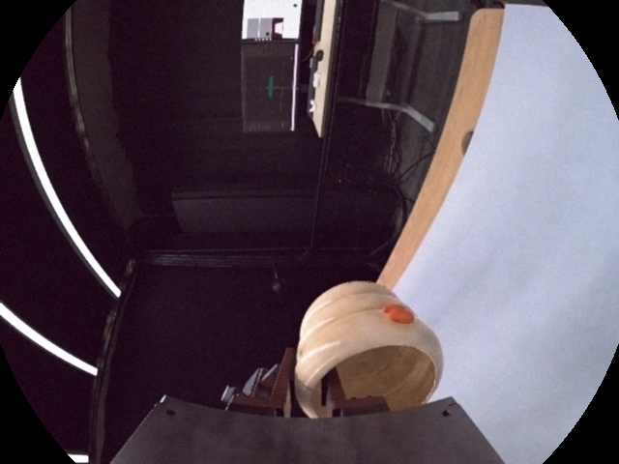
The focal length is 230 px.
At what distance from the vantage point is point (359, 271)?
177.3 cm

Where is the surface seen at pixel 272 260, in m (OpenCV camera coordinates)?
(-0.244, 0.187, 1.466)

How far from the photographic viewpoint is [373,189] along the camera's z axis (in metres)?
1.65

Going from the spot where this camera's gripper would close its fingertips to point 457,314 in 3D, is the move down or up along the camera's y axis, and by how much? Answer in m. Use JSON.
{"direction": "down", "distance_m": 0.040}

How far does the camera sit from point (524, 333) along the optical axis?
0.551 ft

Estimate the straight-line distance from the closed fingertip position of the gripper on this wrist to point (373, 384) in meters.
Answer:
0.08

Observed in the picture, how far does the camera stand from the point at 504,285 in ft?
0.71

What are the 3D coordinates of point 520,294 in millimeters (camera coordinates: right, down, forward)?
(262, 77, 186)

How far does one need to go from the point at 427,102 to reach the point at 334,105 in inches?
31.28

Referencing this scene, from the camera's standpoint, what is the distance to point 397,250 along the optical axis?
1.870ft

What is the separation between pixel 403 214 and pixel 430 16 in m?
1.46

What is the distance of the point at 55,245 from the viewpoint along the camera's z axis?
613mm

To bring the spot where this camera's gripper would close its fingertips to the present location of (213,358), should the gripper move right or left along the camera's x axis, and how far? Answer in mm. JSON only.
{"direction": "left", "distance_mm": 584}

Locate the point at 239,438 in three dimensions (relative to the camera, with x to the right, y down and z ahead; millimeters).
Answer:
(-28, 82, 60)

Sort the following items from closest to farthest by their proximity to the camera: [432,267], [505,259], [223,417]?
[223,417] < [505,259] < [432,267]

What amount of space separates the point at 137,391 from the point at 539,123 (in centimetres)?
181.2

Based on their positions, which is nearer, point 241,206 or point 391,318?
point 391,318

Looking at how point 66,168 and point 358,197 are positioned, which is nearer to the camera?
point 66,168

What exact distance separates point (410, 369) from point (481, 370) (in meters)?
0.20

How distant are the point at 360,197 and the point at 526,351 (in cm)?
155.4

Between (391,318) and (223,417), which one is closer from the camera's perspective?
(223,417)

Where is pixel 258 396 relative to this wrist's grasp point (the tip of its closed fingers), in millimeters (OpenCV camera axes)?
(-75, 147, 119)

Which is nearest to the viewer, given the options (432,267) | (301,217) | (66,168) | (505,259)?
(505,259)

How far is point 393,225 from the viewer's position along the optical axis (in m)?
1.80

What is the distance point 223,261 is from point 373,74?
1.59 metres

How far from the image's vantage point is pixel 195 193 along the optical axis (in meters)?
1.46

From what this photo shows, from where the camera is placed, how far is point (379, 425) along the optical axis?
0.07 m
